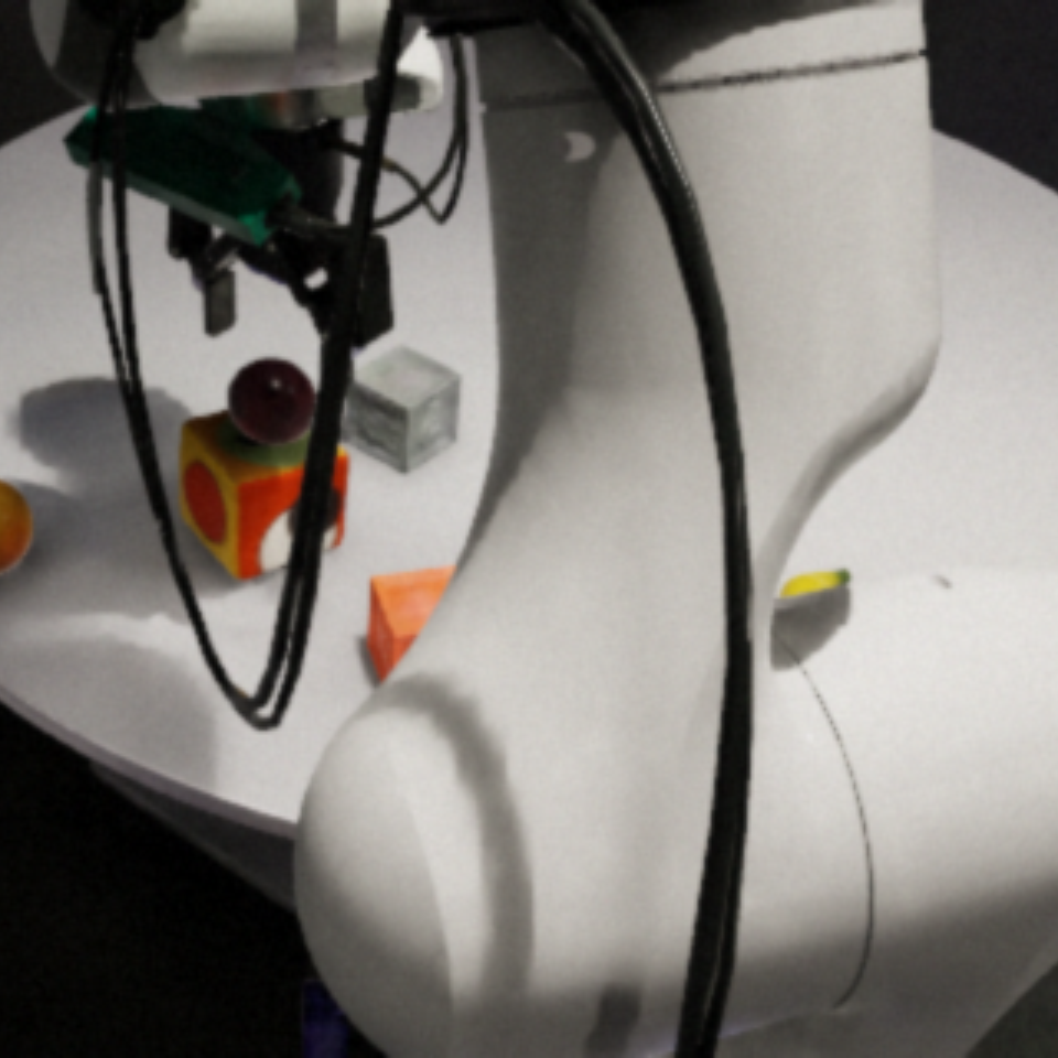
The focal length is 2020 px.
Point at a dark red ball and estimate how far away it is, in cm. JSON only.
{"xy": [276, 385], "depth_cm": 117.8}
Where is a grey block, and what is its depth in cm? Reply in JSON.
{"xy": [424, 401], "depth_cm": 130.2}
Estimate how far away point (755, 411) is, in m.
0.468
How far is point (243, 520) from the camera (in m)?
1.197
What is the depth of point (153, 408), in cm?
137.2
